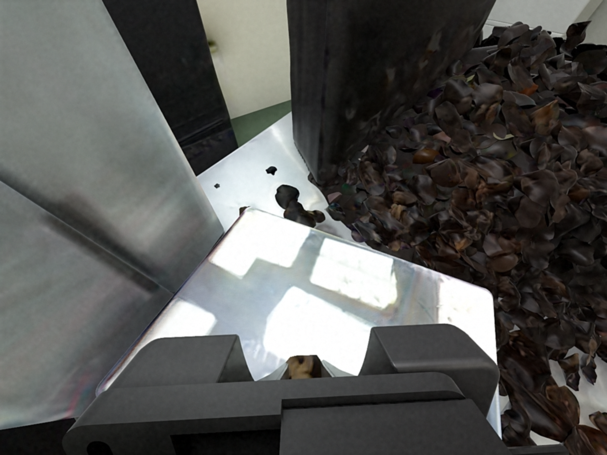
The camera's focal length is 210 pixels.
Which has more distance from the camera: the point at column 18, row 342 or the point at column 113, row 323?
the point at column 113, row 323
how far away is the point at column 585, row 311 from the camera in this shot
27.7 centimeters
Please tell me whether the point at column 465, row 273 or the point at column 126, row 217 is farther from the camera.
the point at column 465, row 273
